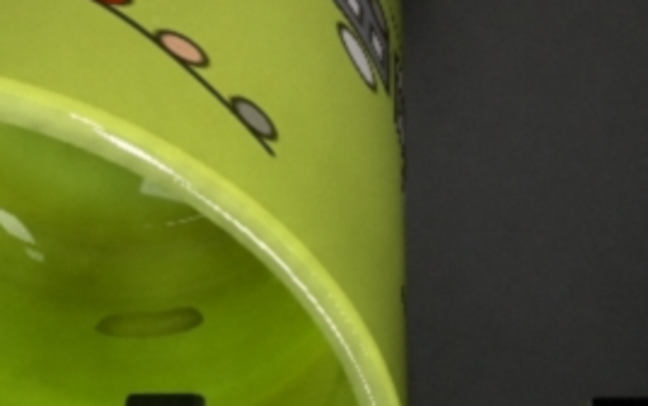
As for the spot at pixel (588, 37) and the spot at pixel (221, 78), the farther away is the spot at pixel (588, 37).
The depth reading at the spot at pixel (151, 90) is 11.2 cm.
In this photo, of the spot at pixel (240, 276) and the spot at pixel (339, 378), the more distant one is the spot at pixel (240, 276).
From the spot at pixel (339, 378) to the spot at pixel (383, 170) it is 3.4 cm.
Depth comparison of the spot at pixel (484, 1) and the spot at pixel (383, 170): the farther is the spot at pixel (484, 1).
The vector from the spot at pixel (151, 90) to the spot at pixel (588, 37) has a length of 10.7 cm.
